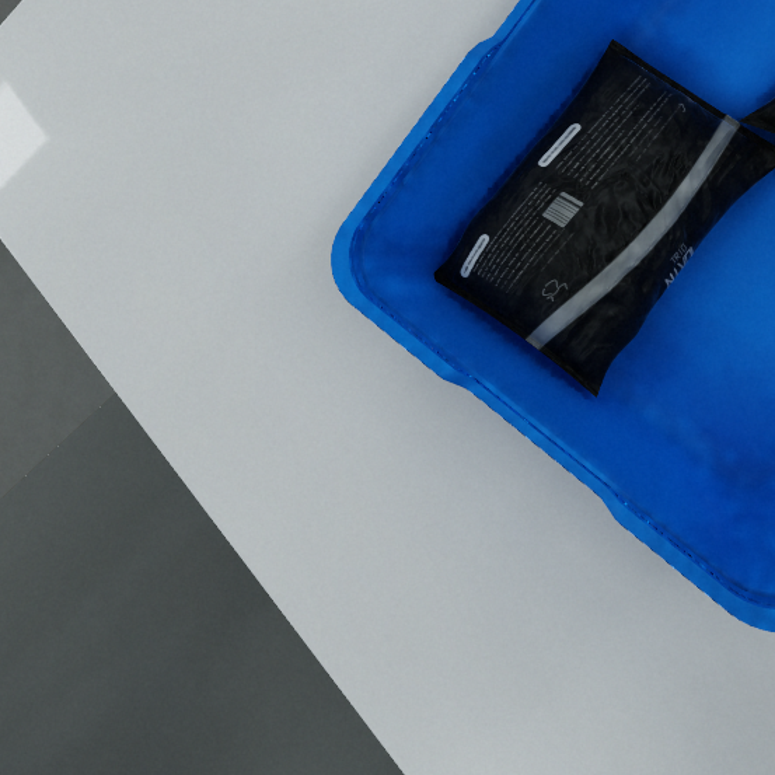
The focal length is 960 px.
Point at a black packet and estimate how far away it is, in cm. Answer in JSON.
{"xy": [579, 219], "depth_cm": 41.1}
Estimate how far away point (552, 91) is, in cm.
44.6
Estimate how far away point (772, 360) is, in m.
0.425
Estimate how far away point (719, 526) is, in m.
0.392
